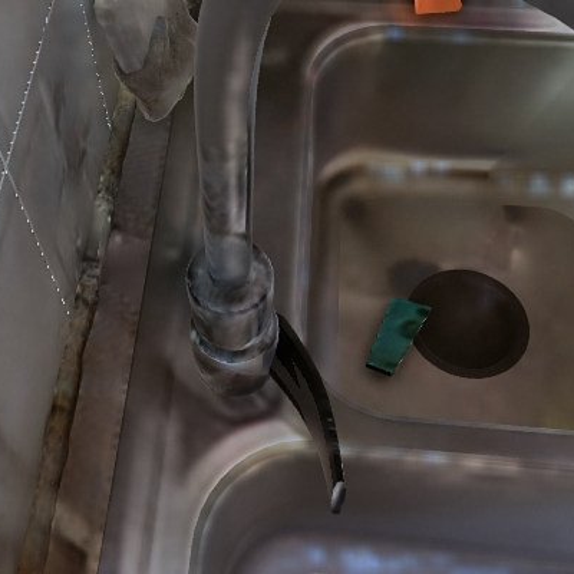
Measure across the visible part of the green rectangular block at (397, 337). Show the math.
Actual size ≈ 2.8 cm
Edges: (379, 329), (411, 343)
Apparent size = √((411 - 379)² + (343 - 329)²) = 35 px
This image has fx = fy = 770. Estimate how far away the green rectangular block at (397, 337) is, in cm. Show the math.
Depth = focal length × actual size / apparent size = 770 × 2.8 / 35 = 61.6 cm
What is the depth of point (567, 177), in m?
0.688
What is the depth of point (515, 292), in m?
0.656
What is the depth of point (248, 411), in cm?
43.9
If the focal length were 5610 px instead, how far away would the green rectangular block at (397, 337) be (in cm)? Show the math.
Depth = focal length × actual size / apparent size = 5610 × 2.8 / 35 = 448.8 cm
